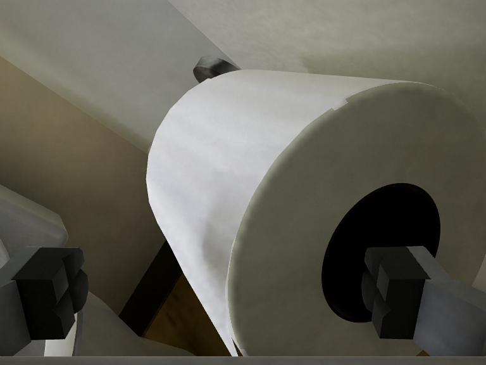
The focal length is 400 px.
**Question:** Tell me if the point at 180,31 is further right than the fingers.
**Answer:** nope

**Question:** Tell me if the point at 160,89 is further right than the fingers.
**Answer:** nope

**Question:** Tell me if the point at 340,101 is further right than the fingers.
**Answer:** yep

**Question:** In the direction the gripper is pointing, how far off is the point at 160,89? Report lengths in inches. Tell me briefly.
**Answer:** Looking down the gripper's axis, the fingertips are behind the point at 160,89 by 12.4in.

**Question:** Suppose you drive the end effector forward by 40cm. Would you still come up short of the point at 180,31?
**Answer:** nope

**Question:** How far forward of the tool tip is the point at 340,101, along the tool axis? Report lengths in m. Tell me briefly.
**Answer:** Looking down the gripper's axis, the fingertips are behind the point at 340,101 by 0.005m.

